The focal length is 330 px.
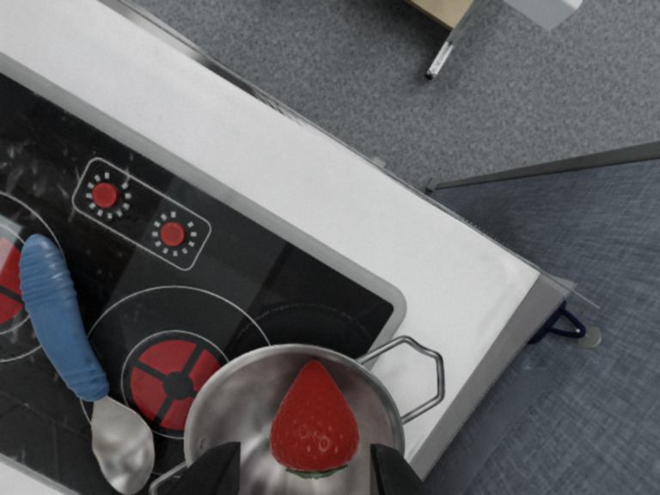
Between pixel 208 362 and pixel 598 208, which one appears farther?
pixel 598 208

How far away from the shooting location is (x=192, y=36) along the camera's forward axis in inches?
29.67

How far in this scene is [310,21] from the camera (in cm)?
74.8

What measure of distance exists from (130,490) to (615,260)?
331 mm

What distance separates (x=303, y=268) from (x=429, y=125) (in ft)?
2.37

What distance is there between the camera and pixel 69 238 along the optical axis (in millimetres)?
165

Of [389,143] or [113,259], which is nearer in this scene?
[113,259]

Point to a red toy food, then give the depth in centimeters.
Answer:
(307, 445), 13.4 centimeters

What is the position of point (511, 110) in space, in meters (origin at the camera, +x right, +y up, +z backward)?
(0.424, 0.320, -0.771)

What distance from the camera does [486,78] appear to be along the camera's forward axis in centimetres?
76.2

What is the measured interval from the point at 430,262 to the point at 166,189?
0.14 meters

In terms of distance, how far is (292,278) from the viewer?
167mm

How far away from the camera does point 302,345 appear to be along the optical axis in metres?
0.14

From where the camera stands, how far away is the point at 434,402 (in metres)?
0.14

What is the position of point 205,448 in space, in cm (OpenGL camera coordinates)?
(-5.8, -9.4, -15.5)

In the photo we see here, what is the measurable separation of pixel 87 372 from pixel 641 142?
3.599 feet

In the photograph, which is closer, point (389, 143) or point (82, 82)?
point (82, 82)

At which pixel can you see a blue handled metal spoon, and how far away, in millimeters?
[64, 331], 154 millimeters

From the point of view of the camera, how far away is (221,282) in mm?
168
